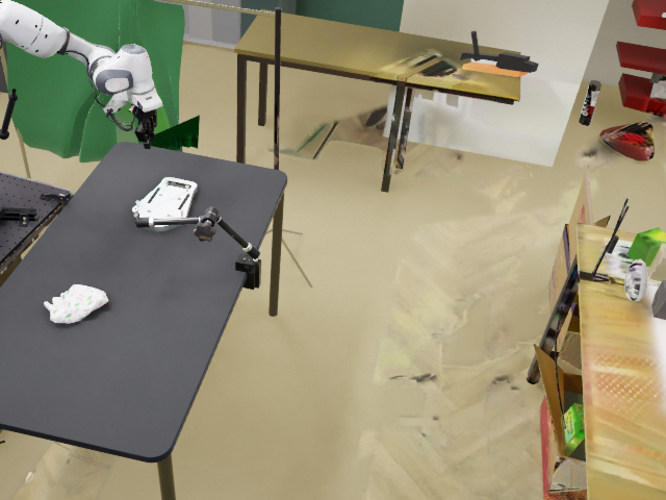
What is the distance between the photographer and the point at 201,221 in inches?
86.85

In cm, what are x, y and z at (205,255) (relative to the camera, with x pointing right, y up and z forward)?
(-41.7, -1.9, 242.9)

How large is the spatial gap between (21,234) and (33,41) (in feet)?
2.216

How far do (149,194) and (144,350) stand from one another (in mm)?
707

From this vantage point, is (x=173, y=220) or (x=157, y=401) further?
(x=173, y=220)

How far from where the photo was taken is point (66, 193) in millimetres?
2609

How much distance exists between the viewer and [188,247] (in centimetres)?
245.3

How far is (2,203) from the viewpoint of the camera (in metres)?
2.536

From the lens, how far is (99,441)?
73.75 inches

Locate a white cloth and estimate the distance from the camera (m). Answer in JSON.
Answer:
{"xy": [82, 295], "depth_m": 2.208}

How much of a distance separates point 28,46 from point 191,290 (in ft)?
2.742

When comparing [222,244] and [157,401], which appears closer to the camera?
[157,401]

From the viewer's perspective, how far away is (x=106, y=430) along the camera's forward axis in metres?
1.898

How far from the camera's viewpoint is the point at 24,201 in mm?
2555

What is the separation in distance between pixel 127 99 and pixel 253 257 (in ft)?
2.104

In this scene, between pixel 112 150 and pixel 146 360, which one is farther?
pixel 112 150

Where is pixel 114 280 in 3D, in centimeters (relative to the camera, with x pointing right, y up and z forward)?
(-67.7, -9.5, 230.7)

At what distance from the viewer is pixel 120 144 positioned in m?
2.868
